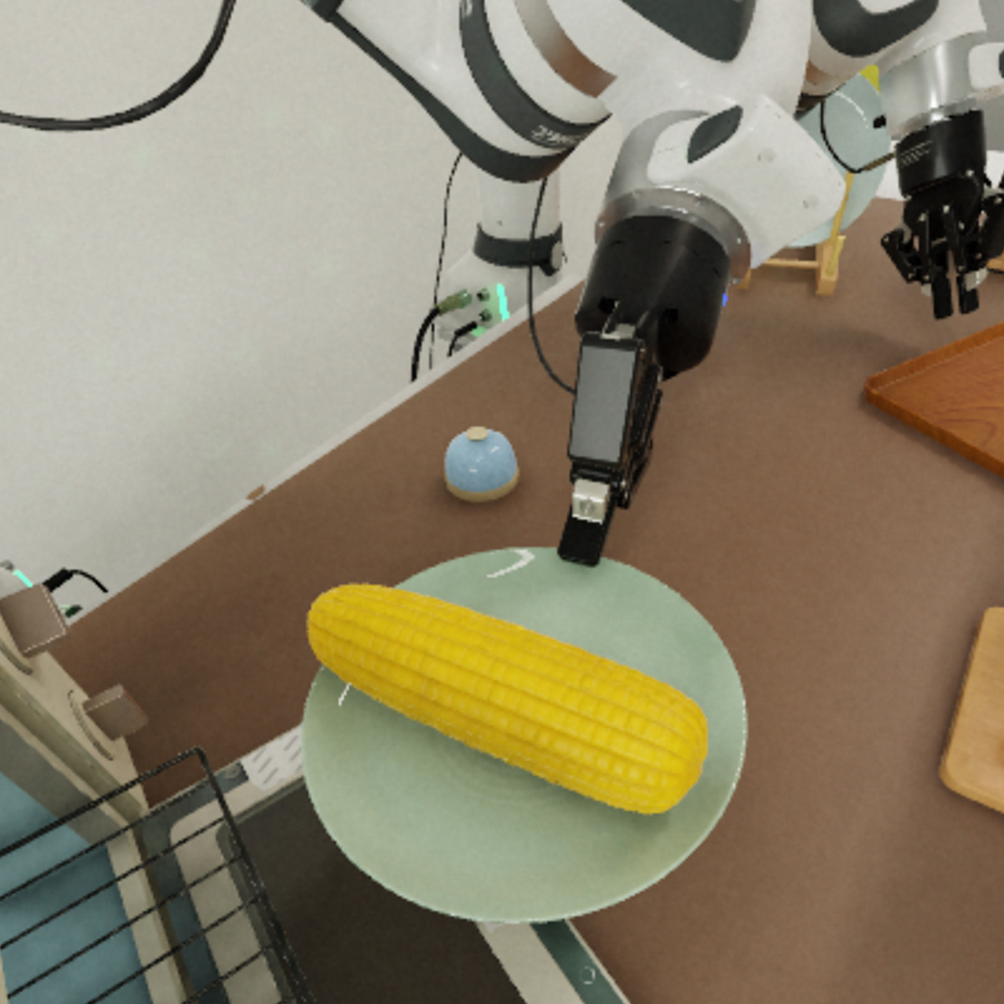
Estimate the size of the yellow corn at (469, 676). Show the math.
True span ~ 16.9 cm
Endpoints: (309, 614), (702, 768)
Span in pixels = sqrt((702 - 309)**2 + (768 - 614)**2) = 422 px
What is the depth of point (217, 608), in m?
0.52
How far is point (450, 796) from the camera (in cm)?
27.5
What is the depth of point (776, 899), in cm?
36.2
